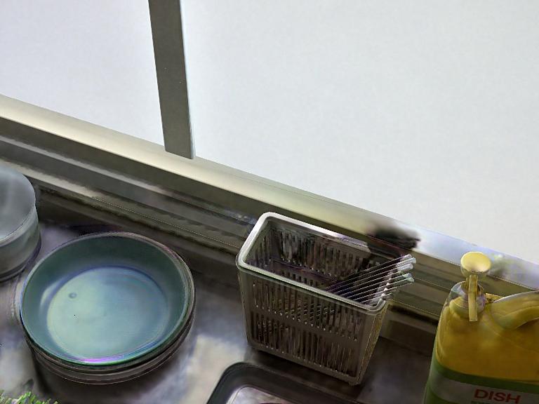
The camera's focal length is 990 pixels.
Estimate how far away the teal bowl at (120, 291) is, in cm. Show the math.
Physical size ≈ 19.6 cm
Opposite edges: (20, 299), (188, 299)
Size in pixels = 188 - 20 = 168 px
Depth = focal length * physical size / size in pixels = 990 * 19.6 / 168 = 115.5 cm
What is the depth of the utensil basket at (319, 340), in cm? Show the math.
Physical size ≈ 16.5 cm
Opposite edges: (237, 274), (383, 321)
Size in pixels = sqrt((383 - 237)^2 + (321 - 274)^2) = 153 px
Depth = focal length * physical size / size in pixels = 990 * 16.5 / 153 = 106.8 cm
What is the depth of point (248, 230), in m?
1.177
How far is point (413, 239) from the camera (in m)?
1.106
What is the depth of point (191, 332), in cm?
118.4
